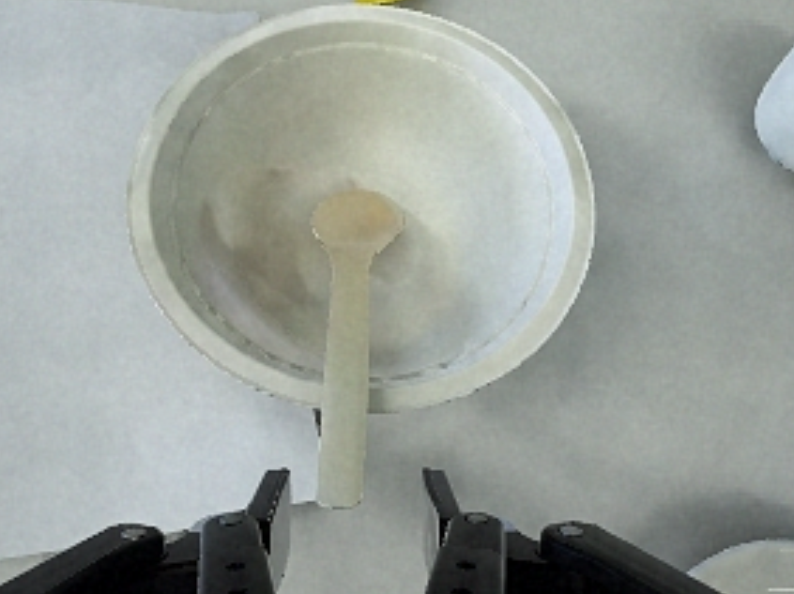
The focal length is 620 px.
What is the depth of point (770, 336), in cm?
24.7
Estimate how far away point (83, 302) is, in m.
0.25
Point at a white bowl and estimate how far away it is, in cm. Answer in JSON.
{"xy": [223, 274], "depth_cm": 22.9}
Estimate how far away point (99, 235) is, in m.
0.26
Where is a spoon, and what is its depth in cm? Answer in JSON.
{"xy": [344, 229], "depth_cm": 25.2}
